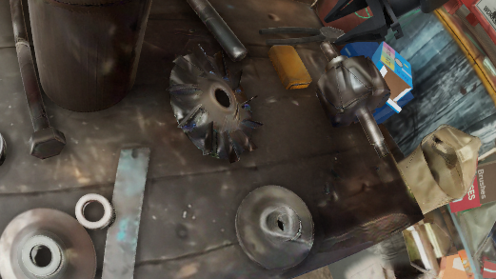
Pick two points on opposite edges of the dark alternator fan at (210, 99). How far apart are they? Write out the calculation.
Real size ≈ 10.1 cm
Edges: (184, 56), (242, 153)
Apparent size = √((242 - 184)² + (153 - 56)²) = 113 px
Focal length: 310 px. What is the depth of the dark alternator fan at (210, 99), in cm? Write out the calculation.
Distance from the camera = focal length · real size / apparent size = 310 · 10.1 / 113 = 27.7 cm
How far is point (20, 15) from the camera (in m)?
0.269
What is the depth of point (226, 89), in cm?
28.2
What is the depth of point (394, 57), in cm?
63.7
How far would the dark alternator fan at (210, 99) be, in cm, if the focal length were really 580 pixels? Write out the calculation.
Distance from the camera = focal length · real size / apparent size = 580 · 10.1 / 113 = 51.8 cm
